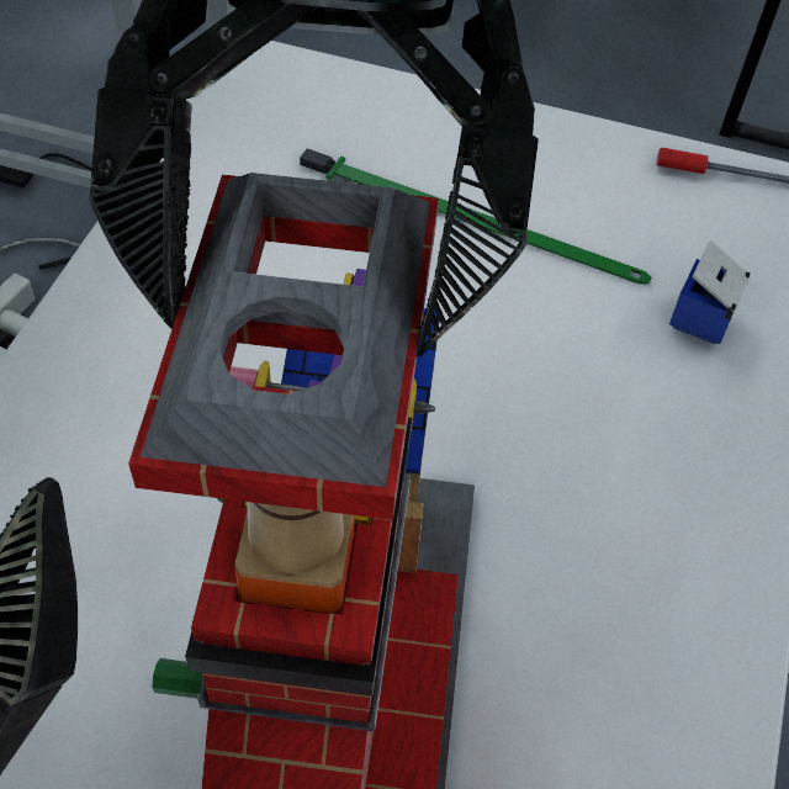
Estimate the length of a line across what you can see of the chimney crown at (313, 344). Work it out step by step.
True size ≈ 8.2 cm
Endpoints: (174, 324), (416, 360)
Apparent size = √((416 - 174)² + (360 - 324)²) = 245 px
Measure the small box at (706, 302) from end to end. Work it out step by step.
True size ≈ 6.7 cm
Endpoints: (692, 335), (728, 255)
Apparent size = √((728 - 692)² + (335 - 255)²) = 88 px
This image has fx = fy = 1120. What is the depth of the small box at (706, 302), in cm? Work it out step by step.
Depth = focal length × true size / apparent size = 1120 × 6.7 / 88 = 85.3 cm
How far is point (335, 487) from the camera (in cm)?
33.9
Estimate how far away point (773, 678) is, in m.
0.714
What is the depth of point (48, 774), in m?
0.661
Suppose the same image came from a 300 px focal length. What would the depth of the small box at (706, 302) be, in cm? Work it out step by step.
Depth = focal length × true size / apparent size = 300 × 6.7 / 88 = 22.8 cm
